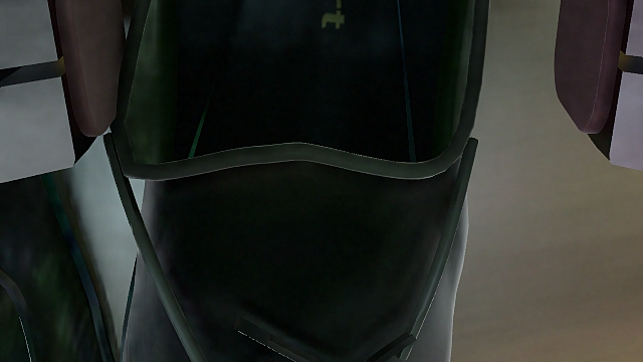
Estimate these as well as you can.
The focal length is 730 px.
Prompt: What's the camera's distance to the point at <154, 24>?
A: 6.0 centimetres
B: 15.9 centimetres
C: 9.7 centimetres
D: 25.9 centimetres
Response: B: 15.9 centimetres

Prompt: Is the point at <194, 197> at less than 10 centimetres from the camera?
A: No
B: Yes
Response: A: No

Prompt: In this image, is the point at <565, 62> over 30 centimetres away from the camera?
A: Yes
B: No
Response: B: No

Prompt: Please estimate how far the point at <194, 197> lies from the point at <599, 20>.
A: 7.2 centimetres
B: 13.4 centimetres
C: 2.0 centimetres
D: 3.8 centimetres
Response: A: 7.2 centimetres

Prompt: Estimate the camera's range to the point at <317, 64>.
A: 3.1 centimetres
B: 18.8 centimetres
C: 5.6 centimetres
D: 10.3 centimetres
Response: B: 18.8 centimetres

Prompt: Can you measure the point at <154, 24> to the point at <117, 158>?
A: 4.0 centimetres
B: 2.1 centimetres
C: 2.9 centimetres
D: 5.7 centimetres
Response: A: 4.0 centimetres

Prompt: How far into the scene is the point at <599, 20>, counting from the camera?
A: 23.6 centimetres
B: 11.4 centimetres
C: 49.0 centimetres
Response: B: 11.4 centimetres

